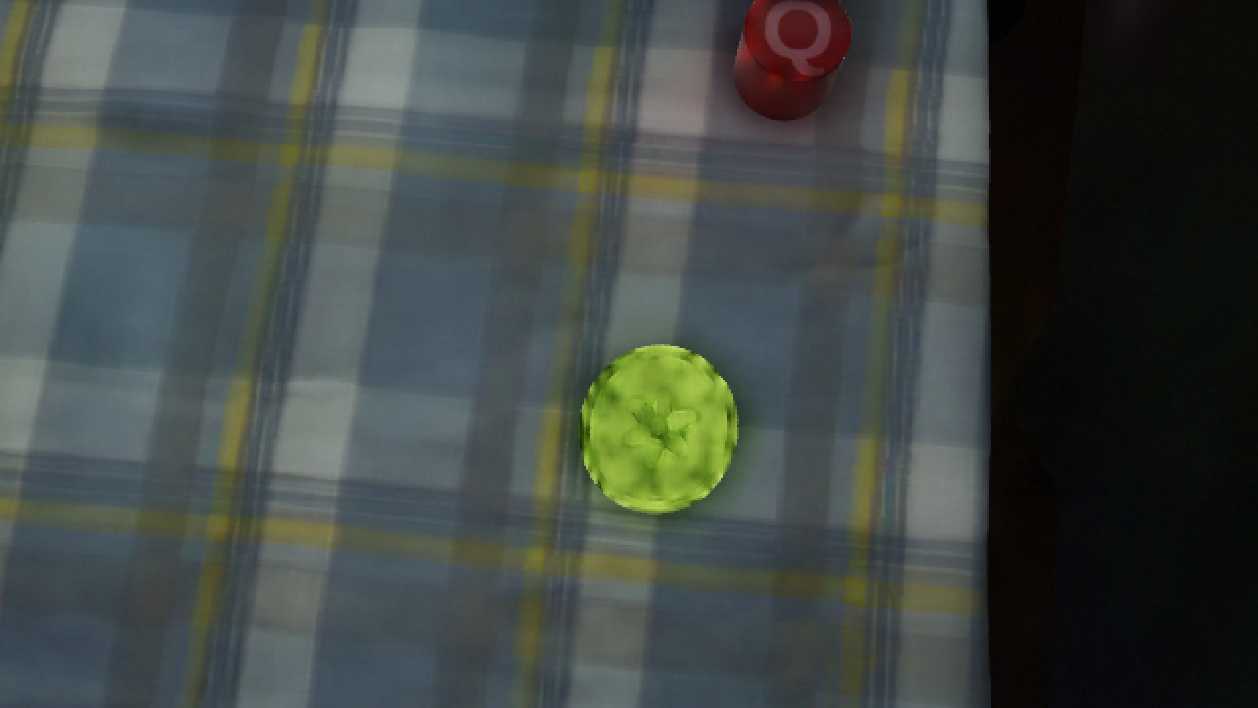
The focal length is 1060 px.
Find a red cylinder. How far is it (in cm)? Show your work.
Location: (787, 83)
Opposite edges: (735, 60), (843, 60)
Apparent span = 843 − 735 = 108 px
Actual span ≈ 3.1 cm
Distance from the camera = focal length × actual span / apparent span = 1060 × 3.1 / 108 = 30.4 cm
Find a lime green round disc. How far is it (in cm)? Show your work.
Location: (679, 427)
Opposite edges: (658, 346), (658, 513)
Apparent span = 513 − 346 = 167 px
Actual span ≈ 4.6 cm
Distance from the camera = focal length × actual span / apparent span = 1060 × 4.6 / 167 = 29.2 cm
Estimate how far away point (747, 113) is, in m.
0.32
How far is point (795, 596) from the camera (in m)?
0.29
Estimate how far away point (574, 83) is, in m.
0.32
